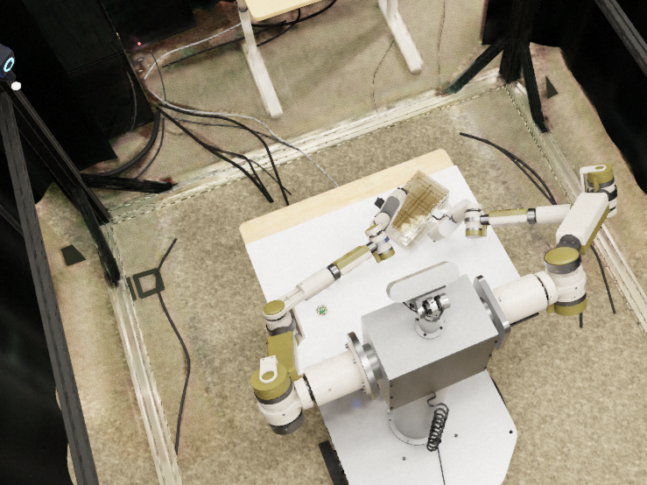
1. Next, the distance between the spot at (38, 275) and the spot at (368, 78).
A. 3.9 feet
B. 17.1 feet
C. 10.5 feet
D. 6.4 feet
D
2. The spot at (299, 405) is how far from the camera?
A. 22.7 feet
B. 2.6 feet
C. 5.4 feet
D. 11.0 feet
C
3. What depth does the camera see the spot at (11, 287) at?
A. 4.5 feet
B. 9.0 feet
B
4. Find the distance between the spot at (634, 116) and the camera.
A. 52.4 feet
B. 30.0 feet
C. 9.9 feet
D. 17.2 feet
C
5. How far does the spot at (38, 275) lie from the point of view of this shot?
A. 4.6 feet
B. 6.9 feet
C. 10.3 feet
B
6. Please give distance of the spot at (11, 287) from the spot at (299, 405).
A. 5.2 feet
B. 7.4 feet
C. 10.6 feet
A
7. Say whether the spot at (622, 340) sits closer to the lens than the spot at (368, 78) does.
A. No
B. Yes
B
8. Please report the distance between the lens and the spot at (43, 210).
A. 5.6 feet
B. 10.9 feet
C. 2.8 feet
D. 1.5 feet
B
